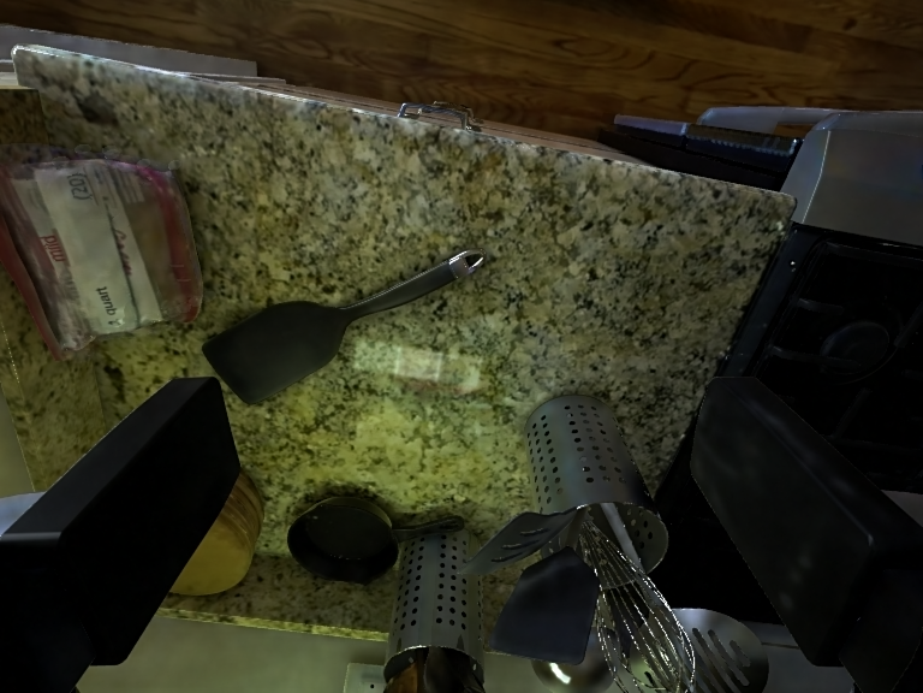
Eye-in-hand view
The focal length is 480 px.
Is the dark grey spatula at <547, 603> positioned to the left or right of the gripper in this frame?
right
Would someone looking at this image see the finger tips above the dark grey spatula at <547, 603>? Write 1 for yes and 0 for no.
1
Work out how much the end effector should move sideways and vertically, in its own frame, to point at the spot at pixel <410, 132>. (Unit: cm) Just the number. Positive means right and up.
(-4.9, +3.8)
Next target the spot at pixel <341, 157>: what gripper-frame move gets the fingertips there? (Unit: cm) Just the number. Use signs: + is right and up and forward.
(-11.7, +1.7, +41.7)
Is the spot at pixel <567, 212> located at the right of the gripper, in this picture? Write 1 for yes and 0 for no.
1
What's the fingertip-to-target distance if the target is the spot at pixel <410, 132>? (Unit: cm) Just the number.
42.0
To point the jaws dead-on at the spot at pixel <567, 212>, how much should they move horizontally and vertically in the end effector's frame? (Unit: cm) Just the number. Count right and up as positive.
(+10.8, -3.6)
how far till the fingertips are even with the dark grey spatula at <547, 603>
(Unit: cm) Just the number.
18.3
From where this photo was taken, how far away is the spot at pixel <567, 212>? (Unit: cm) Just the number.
49.2
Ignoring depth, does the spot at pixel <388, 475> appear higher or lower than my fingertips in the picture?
lower
